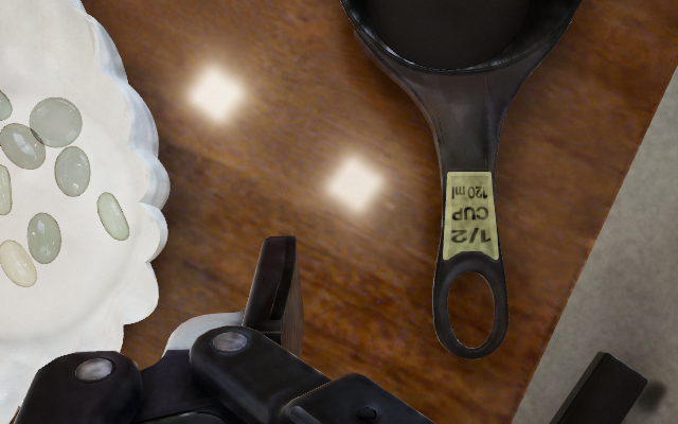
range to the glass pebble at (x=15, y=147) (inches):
10.2
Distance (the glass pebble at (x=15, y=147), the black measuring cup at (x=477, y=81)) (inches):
6.1
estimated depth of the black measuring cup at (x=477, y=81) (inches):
9.3
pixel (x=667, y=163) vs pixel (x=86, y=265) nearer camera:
pixel (x=86, y=265)
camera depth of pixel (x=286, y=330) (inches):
5.0
